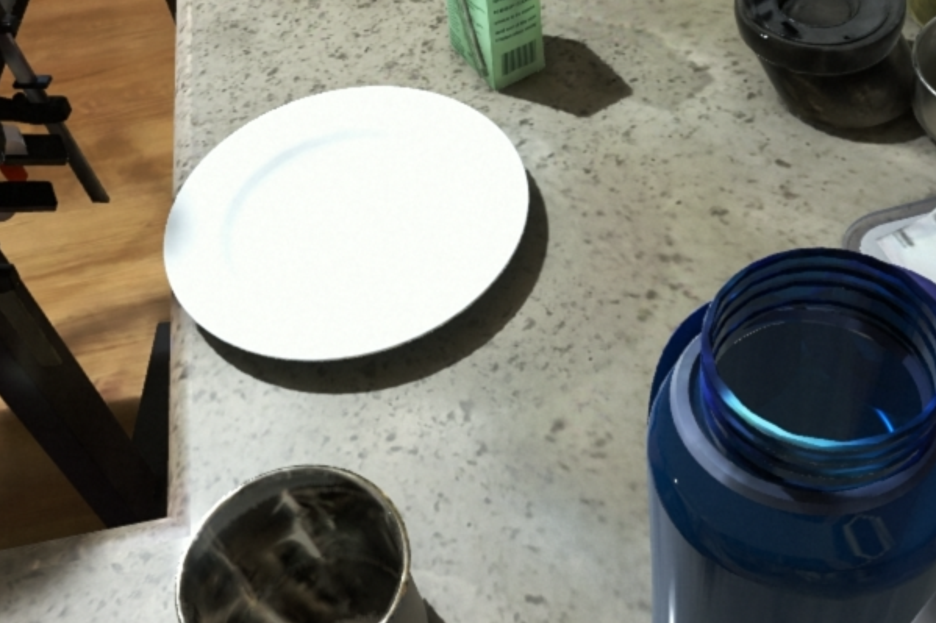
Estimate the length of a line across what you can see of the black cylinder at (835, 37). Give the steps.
Actual size ~ 8.8 cm
Edges: (750, 47), (901, 31)
Apparent size = sqrt((901 - 750)**2 + (47 - 31)**2) = 152 px
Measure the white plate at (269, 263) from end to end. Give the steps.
Actual size ~ 22.1 cm
Edges: (170, 282), (523, 165)
Apparent size = sqrt((523 - 170)**2 + (282 - 165)**2) = 372 px
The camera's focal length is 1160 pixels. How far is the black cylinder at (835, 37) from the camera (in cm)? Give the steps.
Depth = focal length * actual size / apparent size = 1160 * 8.8 / 152 = 67.2 cm
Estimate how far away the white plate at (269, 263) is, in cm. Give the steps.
Depth = focal length * actual size / apparent size = 1160 * 22.1 / 372 = 68.9 cm
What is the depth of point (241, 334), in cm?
64.7
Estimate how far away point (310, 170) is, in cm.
74.4
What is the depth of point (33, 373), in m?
1.216
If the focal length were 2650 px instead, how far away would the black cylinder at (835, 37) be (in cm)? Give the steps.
Depth = focal length * actual size / apparent size = 2650 * 8.8 / 152 = 153.4 cm
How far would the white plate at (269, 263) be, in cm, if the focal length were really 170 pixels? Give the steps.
Depth = focal length * actual size / apparent size = 170 * 22.1 / 372 = 10.1 cm
